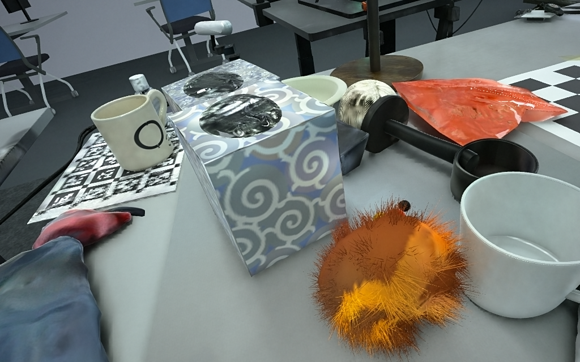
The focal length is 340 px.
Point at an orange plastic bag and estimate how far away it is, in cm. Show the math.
Location: (466, 100)
Edges: (416, 113), (563, 109)
Size in the image = √((563 − 416)² + (113 − 109)²) = 147 px
Real size ≈ 18.0 cm
Depth = focal length × real size ÷ size in the image = 340 × 18.0 ÷ 147 = 41.6 cm
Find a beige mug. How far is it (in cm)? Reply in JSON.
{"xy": [139, 129], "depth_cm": 49.5}
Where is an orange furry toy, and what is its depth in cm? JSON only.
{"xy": [382, 255], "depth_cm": 21.1}
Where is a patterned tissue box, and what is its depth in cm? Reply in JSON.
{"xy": [294, 155], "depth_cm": 27.4}
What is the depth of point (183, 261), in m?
0.350
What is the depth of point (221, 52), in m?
0.871
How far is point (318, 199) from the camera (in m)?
0.313
